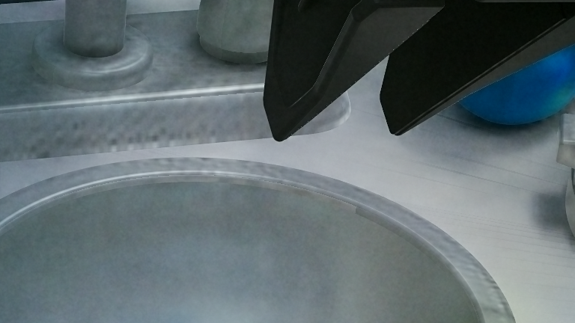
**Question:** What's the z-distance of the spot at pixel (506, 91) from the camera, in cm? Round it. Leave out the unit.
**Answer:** 69

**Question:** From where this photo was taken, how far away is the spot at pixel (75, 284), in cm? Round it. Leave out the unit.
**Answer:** 66

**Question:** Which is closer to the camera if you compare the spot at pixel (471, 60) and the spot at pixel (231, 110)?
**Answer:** spot at pixel (471, 60)

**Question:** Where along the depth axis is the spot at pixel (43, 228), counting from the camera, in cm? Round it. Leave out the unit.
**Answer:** 65

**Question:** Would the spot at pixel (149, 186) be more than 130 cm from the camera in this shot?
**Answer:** no

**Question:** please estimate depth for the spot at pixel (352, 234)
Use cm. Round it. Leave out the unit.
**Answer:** 66

